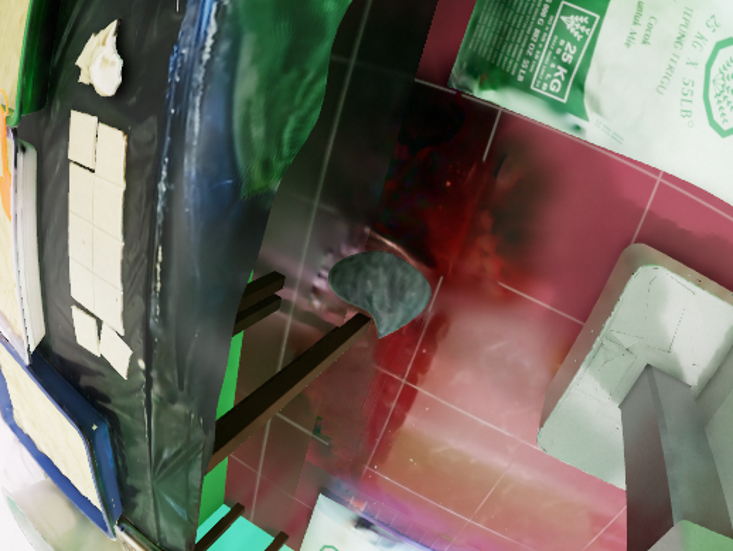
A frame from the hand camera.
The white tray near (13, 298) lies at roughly 528 millimeters from the camera.
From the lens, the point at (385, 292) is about 1241 millimeters away.
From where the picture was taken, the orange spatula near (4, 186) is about 427 millimeters away.
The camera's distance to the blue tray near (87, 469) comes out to 586 millimeters.
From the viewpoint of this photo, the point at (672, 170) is 736 millimeters away.
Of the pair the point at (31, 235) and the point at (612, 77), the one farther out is the point at (612, 77).
